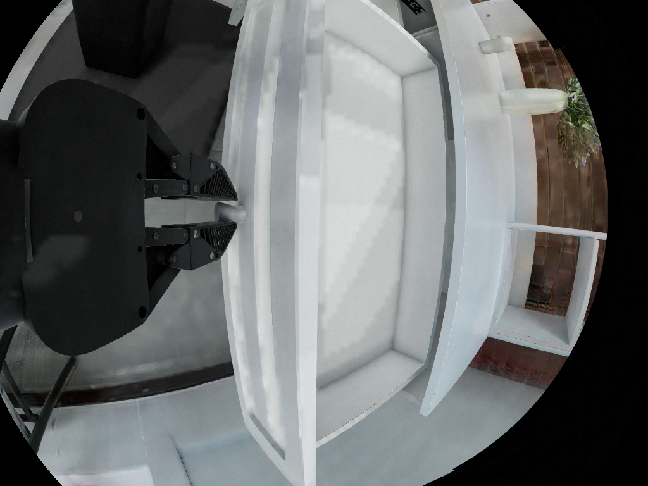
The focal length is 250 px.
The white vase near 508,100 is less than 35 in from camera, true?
yes
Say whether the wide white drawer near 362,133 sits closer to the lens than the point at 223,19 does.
yes
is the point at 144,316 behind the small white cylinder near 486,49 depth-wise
no
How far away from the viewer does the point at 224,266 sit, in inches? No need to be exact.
9 in
